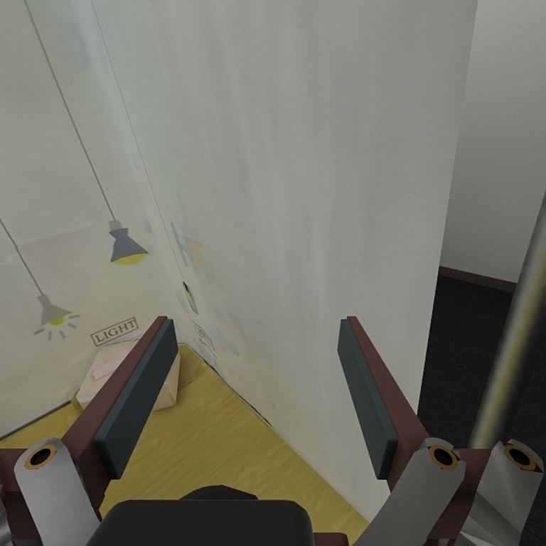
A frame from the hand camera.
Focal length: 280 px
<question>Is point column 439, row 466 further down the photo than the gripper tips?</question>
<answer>yes</answer>
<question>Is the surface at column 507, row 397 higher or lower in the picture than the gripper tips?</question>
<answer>lower</answer>
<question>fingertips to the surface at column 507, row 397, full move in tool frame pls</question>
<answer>191 millimeters right, 96 millimeters down, 33 millimeters forward</answer>
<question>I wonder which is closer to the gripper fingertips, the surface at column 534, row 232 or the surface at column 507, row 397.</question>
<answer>the surface at column 534, row 232</answer>
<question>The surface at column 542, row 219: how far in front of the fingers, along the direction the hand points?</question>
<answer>42 millimeters</answer>
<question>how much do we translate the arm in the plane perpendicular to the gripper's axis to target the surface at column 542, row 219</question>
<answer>169 millimeters right, 43 millimeters up</answer>
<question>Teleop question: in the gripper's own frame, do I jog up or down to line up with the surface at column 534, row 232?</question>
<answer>up</answer>
